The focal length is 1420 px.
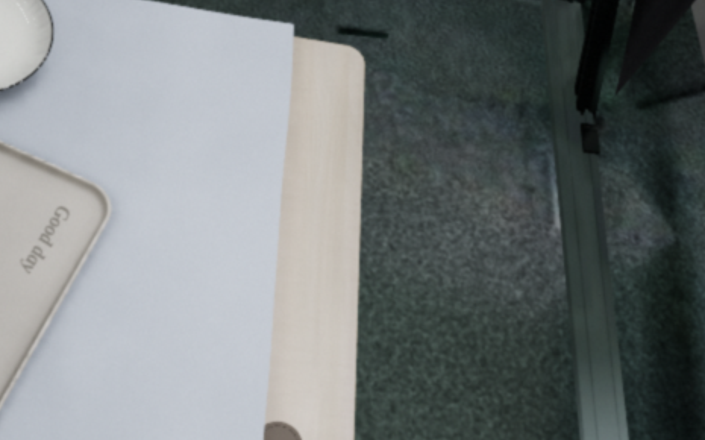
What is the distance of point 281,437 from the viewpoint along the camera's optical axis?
1565 millimetres

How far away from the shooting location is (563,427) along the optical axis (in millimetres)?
2352

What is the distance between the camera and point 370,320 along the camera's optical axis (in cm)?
236.3

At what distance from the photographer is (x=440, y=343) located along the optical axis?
237.3 cm

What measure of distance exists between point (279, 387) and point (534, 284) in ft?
3.164

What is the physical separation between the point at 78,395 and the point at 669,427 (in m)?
1.218

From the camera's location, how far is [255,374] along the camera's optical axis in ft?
5.158

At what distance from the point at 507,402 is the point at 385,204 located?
0.405 m

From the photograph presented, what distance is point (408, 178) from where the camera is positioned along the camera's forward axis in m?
2.514

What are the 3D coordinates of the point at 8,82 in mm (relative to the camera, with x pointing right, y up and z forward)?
(-391, 158, 1652)

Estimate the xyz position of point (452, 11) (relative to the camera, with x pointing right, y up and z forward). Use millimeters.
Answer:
(193, 403, 2720)

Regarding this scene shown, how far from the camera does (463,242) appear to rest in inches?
97.54

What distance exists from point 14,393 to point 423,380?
956 mm

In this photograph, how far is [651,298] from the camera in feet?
8.244

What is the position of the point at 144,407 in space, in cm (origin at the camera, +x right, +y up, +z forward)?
(-21.6, -19.6, 152.6)

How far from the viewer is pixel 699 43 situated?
2.835m
